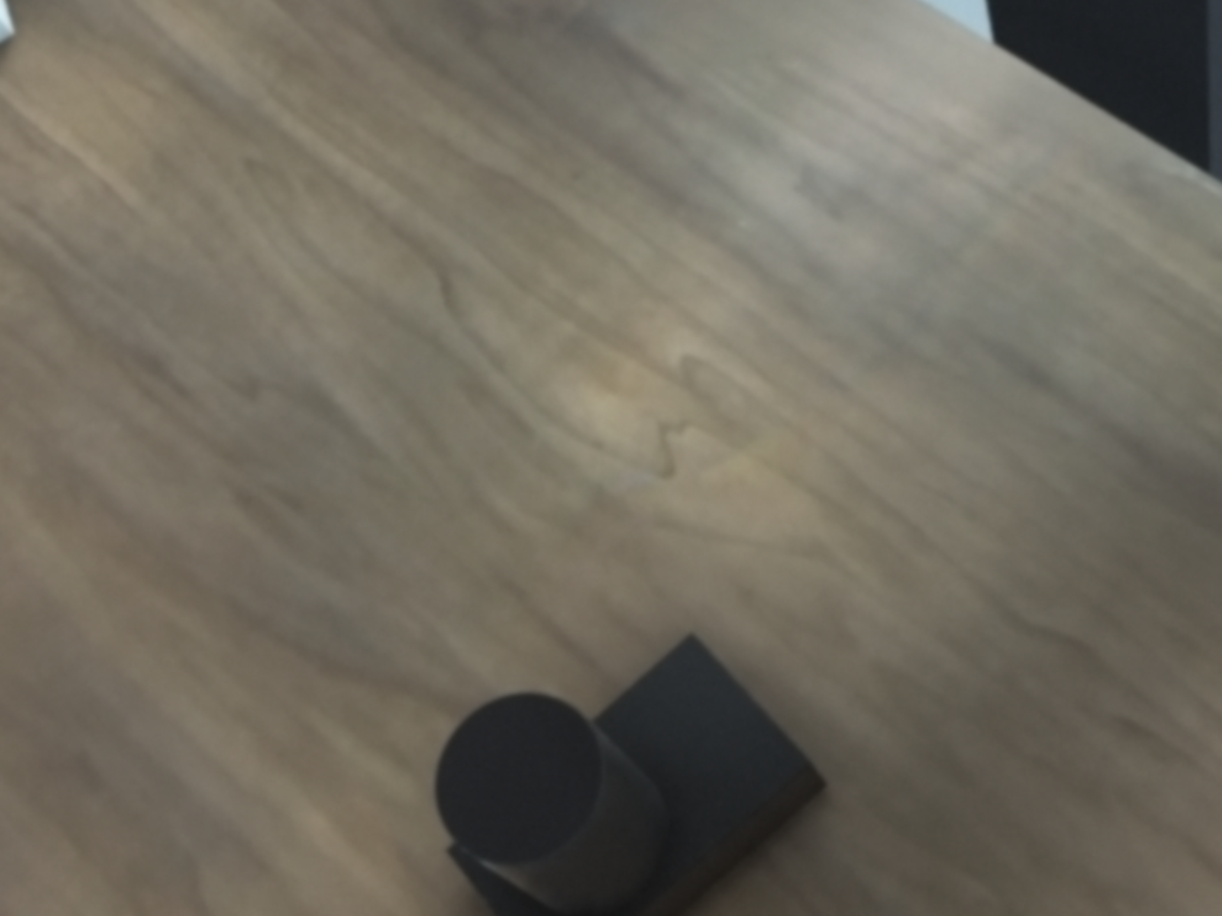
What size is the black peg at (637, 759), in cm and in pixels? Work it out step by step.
True size: about 11.6 cm
Endpoints: (482, 896), (733, 675)
Size in pixels = sqrt((733 - 482)^2 + (896 - 675)^2) = 334 px
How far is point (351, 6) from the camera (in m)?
0.836
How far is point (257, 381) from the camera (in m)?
0.790
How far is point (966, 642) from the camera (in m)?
0.666
